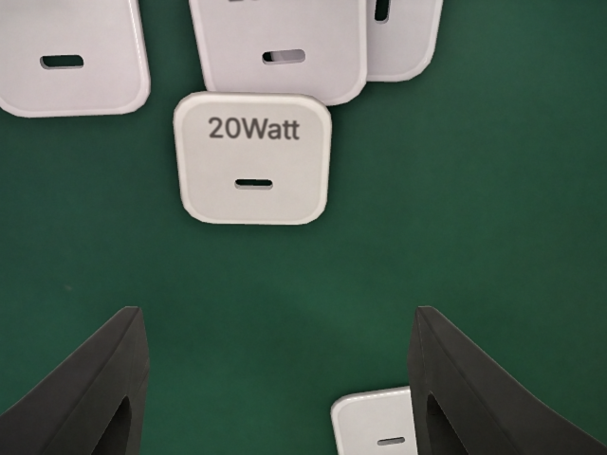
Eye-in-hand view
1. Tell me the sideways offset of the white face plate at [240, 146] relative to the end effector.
0.7 cm to the left.
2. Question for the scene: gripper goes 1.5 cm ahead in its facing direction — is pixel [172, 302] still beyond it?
Yes.
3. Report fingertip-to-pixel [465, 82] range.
6.2 cm.
